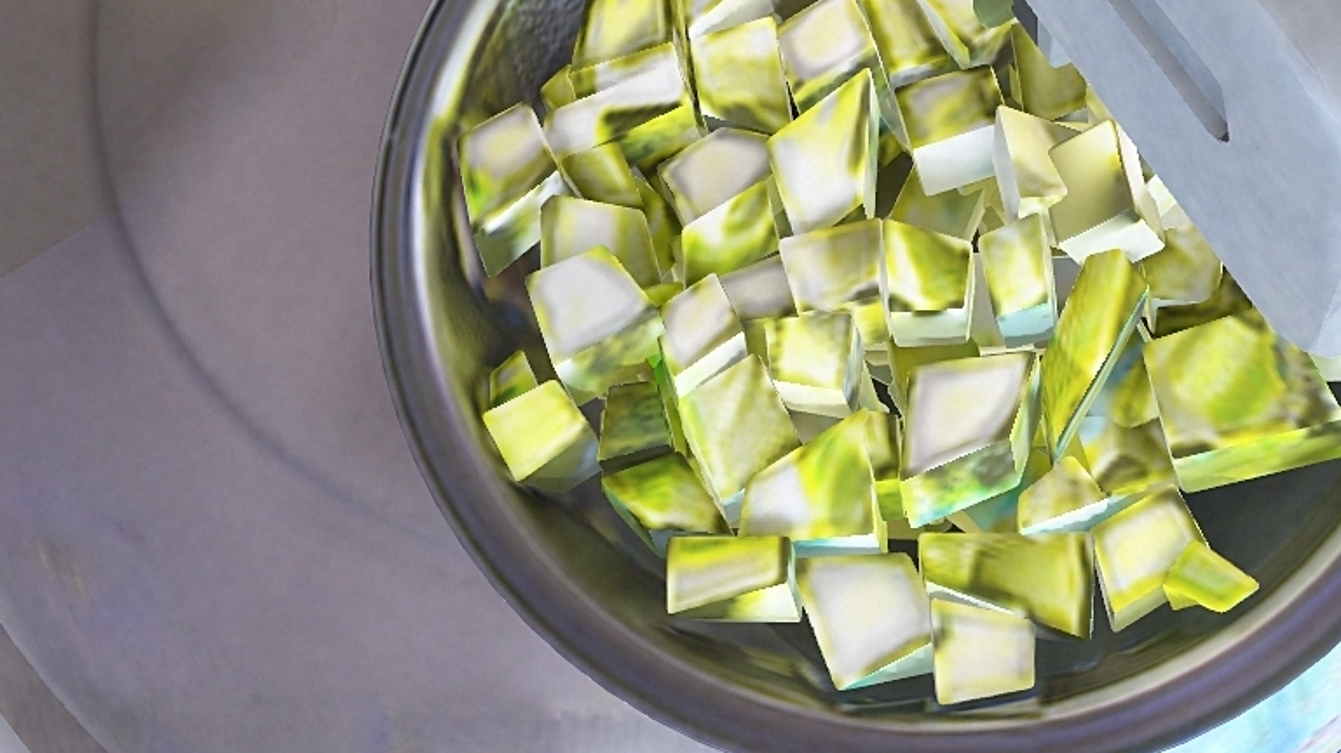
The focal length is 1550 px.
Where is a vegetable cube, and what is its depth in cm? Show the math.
Position in the image: (965, 647)
Endpoints: (933, 652), (1035, 644)
Apparent size = sqrt((1035 - 933)^2 + (652 - 644)^2) = 102 px
Actual size ≈ 2.1 cm
Depth = focal length * actual size / apparent size = 1550 * 2.1 / 102 = 31.9 cm
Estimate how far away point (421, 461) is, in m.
0.32
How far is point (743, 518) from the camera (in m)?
0.32
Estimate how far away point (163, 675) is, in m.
0.42
